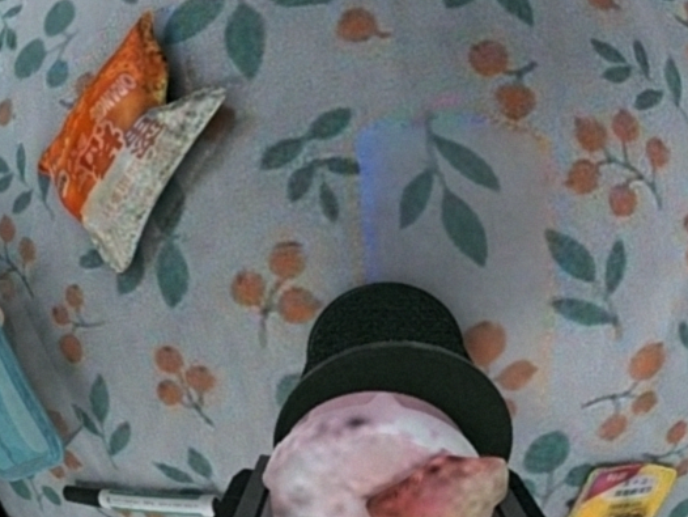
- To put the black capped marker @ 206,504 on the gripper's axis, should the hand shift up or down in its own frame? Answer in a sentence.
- To aim directly at the black capped marker @ 206,504, the end effector must shift, in its own frame, down.
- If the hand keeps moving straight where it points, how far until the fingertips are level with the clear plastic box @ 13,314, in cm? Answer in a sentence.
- The approach-axis offset between the TCP and the clear plastic box @ 13,314 is 9.9 cm.
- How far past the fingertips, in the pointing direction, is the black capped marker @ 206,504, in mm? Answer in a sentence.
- Only counting the approach direction, the black capped marker @ 206,504 is forward of the fingertip plane by 103 mm.
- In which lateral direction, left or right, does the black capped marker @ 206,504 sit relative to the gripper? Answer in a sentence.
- With respect to the fingers, the black capped marker @ 206,504 is located on the left.
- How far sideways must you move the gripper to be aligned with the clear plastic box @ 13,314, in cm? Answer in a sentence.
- I need to move sideways to line up with the clear plastic box @ 13,314, and the move is 24.5 cm left.
